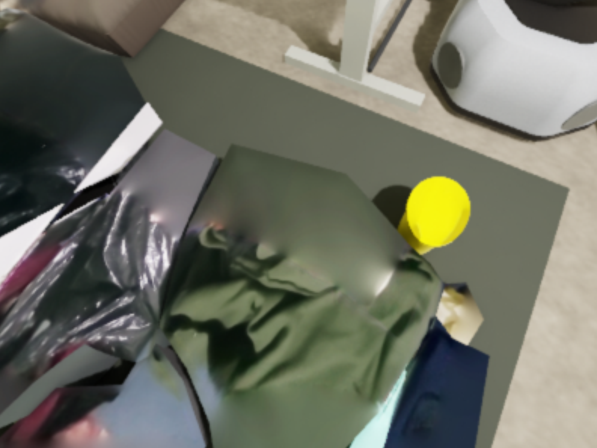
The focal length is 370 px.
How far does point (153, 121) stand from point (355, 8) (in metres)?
0.620

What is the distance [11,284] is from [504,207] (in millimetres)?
1289

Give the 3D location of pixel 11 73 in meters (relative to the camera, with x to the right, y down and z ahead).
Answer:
(-0.828, -0.434, 1.018)

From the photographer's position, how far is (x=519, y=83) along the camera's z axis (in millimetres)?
997

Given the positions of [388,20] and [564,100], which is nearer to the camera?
[564,100]

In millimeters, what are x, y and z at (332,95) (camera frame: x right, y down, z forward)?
(116, -444, 1255)

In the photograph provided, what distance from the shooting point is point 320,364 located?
2.408ft

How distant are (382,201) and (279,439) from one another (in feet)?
2.283

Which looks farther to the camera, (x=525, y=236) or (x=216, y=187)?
(x=525, y=236)

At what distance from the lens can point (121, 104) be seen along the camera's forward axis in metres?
0.982

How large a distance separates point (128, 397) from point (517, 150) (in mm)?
1267

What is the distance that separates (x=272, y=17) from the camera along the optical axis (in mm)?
1384

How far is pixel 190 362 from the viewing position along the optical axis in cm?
76.9

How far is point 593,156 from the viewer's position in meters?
1.147

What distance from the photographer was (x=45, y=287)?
750 mm

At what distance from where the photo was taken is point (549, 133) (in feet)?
3.611

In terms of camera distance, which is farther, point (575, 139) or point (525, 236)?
point (575, 139)
